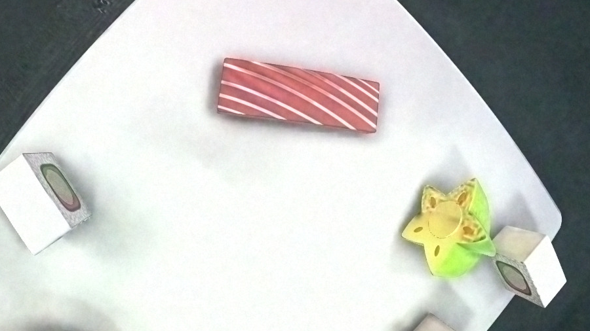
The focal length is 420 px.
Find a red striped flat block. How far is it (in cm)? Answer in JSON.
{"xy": [346, 95], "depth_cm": 18.8}
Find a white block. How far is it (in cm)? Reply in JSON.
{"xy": [39, 217], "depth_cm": 15.5}
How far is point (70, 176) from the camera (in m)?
0.19
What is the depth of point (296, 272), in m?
0.20
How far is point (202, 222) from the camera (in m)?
0.20
